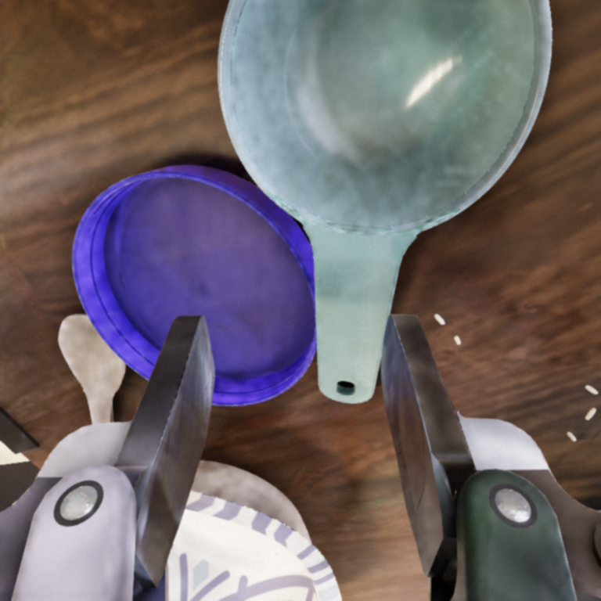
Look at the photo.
Operator: Relative to the gripper, how far over to the left or right is the spot at <185, 516> in centimeters?
Robot: 7.1 centimetres left
Operator: Relative to the gripper, how far over to the left or right is the spot at <326, 503> in centimeters?
Robot: 1.4 centimetres right
Operator: Relative to the gripper, how far over to the left or right is the spot at <495, 360> in centimeters?
Robot: 7.0 centimetres right
